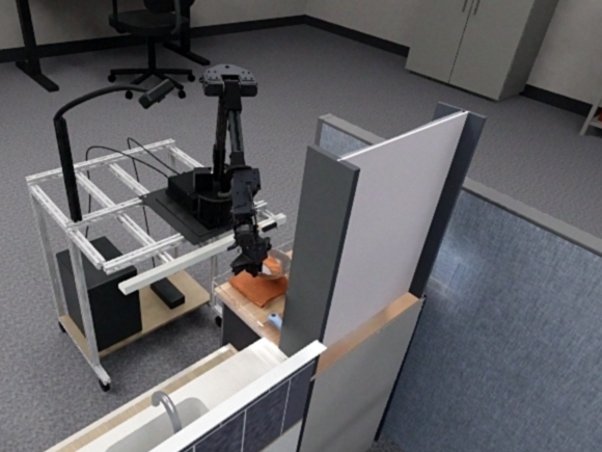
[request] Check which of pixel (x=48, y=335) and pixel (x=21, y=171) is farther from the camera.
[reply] pixel (x=21, y=171)
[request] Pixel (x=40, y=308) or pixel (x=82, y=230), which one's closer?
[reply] pixel (x=40, y=308)
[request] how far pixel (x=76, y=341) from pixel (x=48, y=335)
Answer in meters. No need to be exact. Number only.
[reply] 0.2
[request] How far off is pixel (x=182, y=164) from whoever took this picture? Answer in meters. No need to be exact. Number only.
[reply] 2.7
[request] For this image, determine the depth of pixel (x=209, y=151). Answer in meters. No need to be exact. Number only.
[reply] 2.8
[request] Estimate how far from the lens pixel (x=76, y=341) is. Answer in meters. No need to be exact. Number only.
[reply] 1.5
